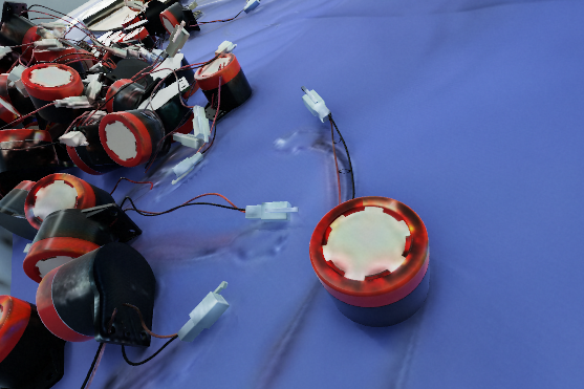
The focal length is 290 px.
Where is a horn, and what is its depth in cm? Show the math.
Location: (388, 246)
Edges: (369, 196), (369, 326)
Apparent size = 326 − 196 = 130 px
True size ≈ 6.2 cm
Distance = focal length × true size ÷ apparent size = 290 × 6.2 ÷ 130 = 13.8 cm
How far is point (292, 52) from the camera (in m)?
0.38
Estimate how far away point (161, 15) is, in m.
0.57
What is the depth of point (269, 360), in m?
0.15
